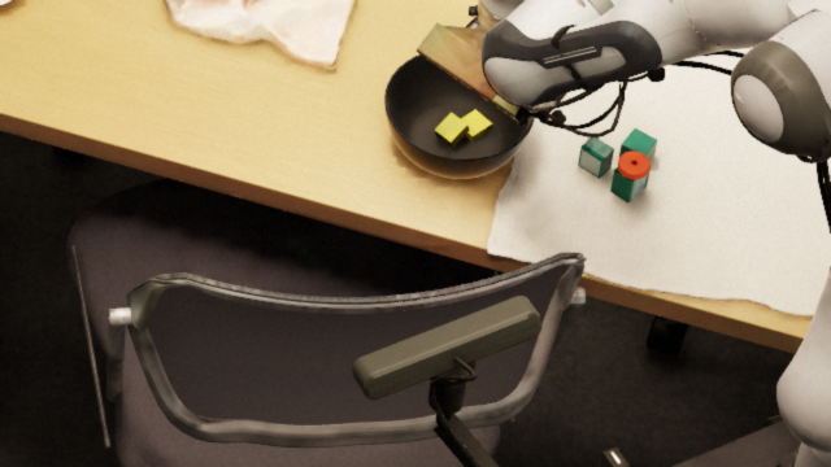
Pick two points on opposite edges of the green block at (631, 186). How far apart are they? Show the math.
Physical size ~ 3.9 cm
Opposite edges: (611, 183), (643, 189)
Size in pixels = sqrt((643 - 611)**2 + (189 - 183)**2) = 33 px
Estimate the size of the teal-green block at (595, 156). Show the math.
Physical size ~ 3.9 cm
Opposite edges: (587, 171), (604, 142)
Size in pixels = sqrt((604 - 587)**2 + (171 - 142)**2) = 34 px
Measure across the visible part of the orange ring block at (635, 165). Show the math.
Physical size ~ 3.7 cm
Opposite edges: (618, 165), (650, 165)
Size in pixels = 650 - 618 = 32 px
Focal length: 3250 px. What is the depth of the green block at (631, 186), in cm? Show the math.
Depth = focal length * physical size / size in pixels = 3250 * 3.9 / 33 = 384.1 cm
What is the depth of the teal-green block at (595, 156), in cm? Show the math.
Depth = focal length * physical size / size in pixels = 3250 * 3.9 / 34 = 372.8 cm
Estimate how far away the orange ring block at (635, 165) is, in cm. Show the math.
Depth = focal length * physical size / size in pixels = 3250 * 3.7 / 32 = 375.8 cm
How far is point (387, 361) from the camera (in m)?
2.921
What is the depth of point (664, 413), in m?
4.768
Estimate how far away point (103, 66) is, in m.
3.760
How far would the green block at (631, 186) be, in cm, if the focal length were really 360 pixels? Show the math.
Depth = focal length * physical size / size in pixels = 360 * 3.9 / 33 = 42.5 cm
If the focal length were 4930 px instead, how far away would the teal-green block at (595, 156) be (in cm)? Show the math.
Depth = focal length * physical size / size in pixels = 4930 * 3.9 / 34 = 565.5 cm
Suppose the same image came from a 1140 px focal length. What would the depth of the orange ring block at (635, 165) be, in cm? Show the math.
Depth = focal length * physical size / size in pixels = 1140 * 3.7 / 32 = 131.8 cm
